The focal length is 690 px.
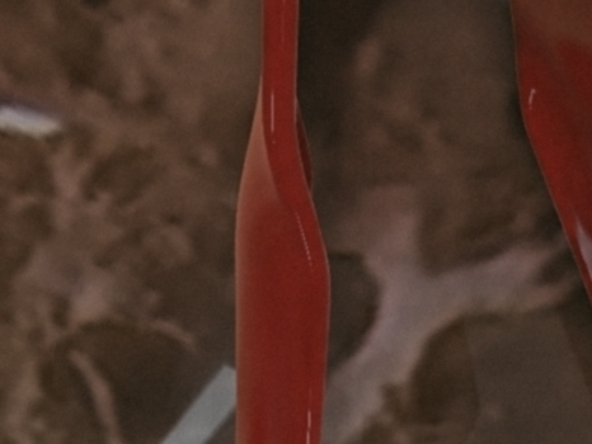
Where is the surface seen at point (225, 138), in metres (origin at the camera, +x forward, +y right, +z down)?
(0.071, -0.007, -0.009)

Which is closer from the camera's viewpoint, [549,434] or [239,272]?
[239,272]

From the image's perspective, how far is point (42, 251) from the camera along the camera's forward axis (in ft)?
0.25

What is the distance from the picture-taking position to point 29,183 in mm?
72

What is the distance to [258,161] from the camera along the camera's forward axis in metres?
0.05

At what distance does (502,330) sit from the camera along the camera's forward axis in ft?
0.27

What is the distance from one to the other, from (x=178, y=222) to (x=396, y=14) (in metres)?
0.03

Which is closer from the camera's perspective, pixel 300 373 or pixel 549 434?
pixel 300 373

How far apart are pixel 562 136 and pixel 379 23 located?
21mm

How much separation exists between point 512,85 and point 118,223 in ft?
0.14

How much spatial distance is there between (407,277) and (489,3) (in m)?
0.03

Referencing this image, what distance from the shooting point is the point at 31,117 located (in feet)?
0.23

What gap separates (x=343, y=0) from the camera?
6.5 cm

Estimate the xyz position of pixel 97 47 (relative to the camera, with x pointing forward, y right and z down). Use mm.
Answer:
(66, -19, -17)

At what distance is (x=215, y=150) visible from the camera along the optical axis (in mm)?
71

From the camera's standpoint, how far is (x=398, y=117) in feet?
0.23

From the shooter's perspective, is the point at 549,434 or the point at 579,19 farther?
the point at 549,434

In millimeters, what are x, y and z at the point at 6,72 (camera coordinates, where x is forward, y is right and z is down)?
(67, -28, -15)

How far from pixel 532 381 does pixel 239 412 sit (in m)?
0.04

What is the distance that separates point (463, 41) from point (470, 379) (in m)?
0.04

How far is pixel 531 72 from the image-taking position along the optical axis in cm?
6.5
